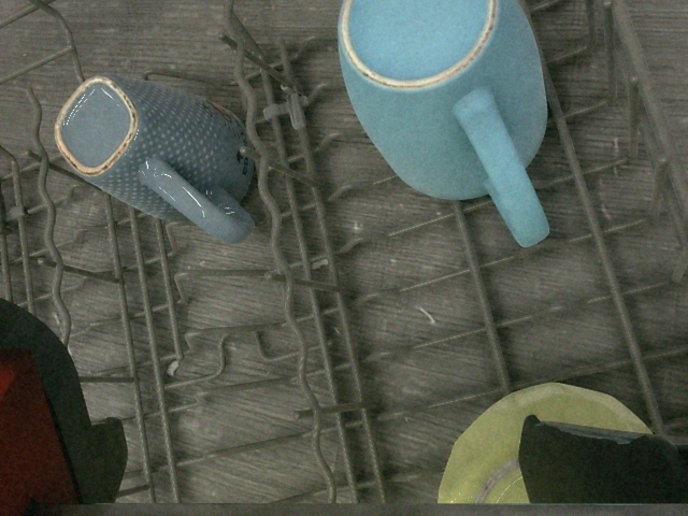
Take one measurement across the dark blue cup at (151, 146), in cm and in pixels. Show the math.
Real size ≈ 10.1 cm
Opposite edges: (59, 114), (250, 182)
Apparent size = √((250 − 59)² + (182 − 114)²) = 203 px
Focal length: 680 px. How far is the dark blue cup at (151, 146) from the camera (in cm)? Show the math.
Distance = focal length × real size / apparent size = 680 × 10.1 / 203 = 33.8 cm
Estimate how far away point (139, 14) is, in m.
0.441
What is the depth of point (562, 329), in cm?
31.3
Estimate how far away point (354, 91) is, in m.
0.258
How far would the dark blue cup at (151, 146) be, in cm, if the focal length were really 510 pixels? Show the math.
Distance = focal length × real size / apparent size = 510 × 10.1 / 203 = 25.4 cm
